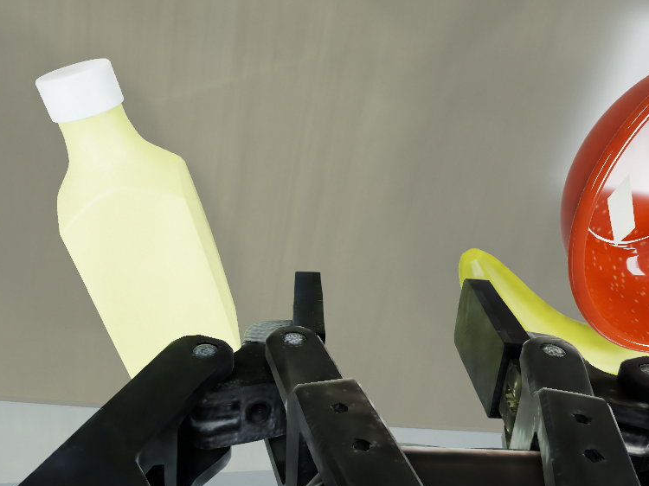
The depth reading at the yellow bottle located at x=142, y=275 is 8.6 inches.
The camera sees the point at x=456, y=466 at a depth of 3.6 inches.
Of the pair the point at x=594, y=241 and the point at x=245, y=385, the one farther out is the point at x=594, y=241.
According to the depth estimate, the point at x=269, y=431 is 4.8 inches from the camera.
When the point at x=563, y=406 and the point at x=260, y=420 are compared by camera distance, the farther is the point at x=260, y=420.
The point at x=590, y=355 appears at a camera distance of 12.5 inches.
